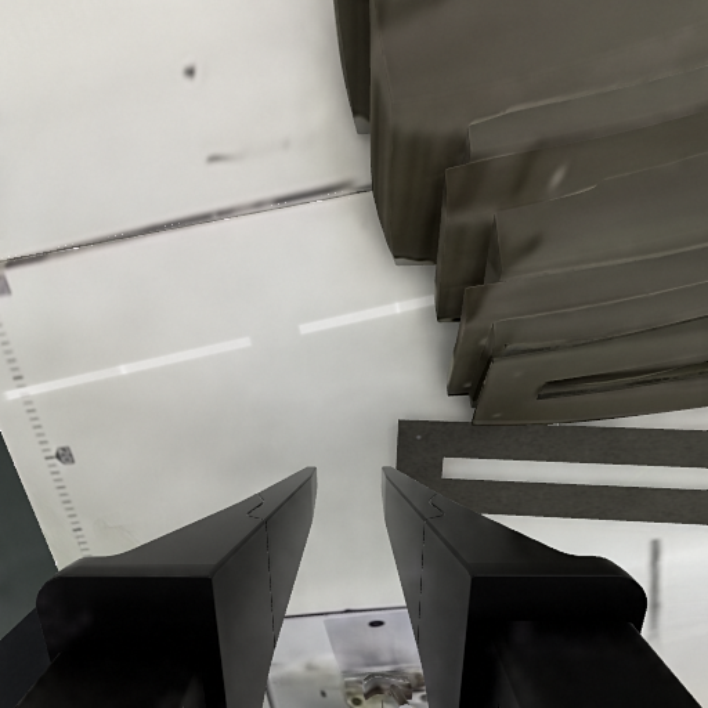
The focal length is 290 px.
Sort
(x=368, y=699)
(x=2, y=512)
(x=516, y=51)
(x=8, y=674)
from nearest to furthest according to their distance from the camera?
(x=516, y=51) < (x=368, y=699) < (x=8, y=674) < (x=2, y=512)

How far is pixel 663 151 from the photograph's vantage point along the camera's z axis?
0.323ft

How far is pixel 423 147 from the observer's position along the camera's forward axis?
0.325 feet

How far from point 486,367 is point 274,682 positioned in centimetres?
25.7

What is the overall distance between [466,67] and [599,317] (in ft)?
0.312

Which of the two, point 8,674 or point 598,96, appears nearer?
point 598,96

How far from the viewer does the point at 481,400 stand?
139 mm

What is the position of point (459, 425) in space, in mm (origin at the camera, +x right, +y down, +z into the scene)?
(56, 38, 157)

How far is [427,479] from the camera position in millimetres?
164

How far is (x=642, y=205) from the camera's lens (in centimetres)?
10.0

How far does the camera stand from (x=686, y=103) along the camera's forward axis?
0.095 metres

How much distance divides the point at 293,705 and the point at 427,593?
245mm

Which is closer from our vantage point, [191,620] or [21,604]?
[191,620]

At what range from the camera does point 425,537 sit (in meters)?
0.066

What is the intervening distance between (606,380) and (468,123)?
0.126 m

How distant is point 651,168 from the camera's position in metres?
0.099

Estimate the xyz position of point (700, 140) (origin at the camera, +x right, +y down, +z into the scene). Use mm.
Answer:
(115, -71, 98)
